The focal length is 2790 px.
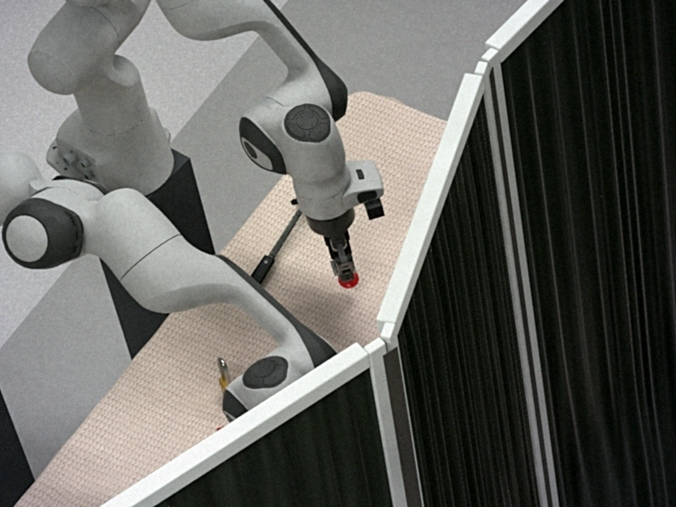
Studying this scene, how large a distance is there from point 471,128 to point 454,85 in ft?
7.61

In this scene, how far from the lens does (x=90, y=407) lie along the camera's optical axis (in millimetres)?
5305

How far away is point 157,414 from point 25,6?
6.341 feet

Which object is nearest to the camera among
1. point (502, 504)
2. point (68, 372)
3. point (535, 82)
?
point (535, 82)

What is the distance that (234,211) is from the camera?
5.57m

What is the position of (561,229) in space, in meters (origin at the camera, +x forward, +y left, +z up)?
(3.785, -0.303, 0.033)

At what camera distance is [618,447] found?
14.035 ft

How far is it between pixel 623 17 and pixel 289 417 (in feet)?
2.76

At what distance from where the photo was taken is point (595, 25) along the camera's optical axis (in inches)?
141.86

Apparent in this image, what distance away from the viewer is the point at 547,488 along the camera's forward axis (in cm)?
410.2

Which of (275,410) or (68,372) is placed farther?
(68,372)

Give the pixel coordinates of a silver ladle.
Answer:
[265, 263]

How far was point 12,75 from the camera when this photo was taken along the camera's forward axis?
19.394 feet

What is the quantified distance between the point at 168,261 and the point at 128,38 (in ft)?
6.71

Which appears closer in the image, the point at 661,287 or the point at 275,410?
the point at 275,410

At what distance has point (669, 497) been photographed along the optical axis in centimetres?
455.9

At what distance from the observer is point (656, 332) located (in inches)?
165.72

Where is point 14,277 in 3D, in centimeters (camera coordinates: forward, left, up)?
(554.3, 64.2, -4.8)
